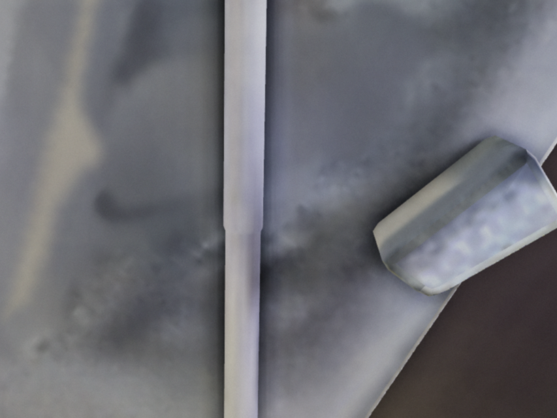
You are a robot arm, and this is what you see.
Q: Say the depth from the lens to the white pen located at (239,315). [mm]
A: About 116mm.
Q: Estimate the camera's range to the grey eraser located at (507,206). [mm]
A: About 96mm.
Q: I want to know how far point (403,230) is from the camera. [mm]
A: About 103mm.
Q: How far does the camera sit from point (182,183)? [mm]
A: About 118mm.
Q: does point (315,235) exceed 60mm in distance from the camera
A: Yep.
